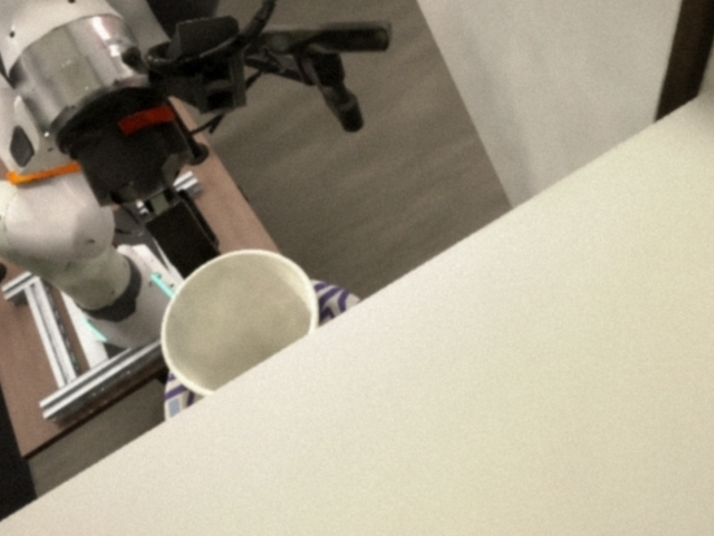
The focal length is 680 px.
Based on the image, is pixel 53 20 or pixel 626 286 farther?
pixel 53 20

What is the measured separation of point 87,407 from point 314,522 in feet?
3.942

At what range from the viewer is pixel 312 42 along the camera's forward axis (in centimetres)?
81.9

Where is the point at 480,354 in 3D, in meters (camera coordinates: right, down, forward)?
(0.035, 0.025, 0.199)

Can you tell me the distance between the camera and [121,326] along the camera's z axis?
3.955ft

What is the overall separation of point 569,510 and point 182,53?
1.154 ft

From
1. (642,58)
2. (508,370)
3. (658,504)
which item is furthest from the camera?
(642,58)

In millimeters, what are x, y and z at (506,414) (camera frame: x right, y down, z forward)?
(41, 40, 189)

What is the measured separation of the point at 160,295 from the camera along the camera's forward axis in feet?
4.076

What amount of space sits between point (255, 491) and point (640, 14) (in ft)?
0.650

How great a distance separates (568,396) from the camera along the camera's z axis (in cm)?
18.8

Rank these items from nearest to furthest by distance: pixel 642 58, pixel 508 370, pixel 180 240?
pixel 508 370
pixel 642 58
pixel 180 240

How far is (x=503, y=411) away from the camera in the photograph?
0.622ft

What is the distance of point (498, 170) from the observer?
588mm

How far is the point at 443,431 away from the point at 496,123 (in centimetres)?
38.3

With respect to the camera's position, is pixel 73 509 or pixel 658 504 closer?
pixel 658 504

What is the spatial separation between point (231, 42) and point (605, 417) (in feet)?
1.075

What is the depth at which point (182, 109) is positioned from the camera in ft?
5.254

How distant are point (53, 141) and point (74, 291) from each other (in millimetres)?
687

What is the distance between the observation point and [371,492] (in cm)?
18.6

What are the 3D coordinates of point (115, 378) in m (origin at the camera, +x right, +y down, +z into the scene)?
(-0.450, 0.206, 1.270)

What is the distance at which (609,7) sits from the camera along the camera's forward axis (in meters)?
0.255

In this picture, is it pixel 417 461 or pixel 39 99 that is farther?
pixel 39 99
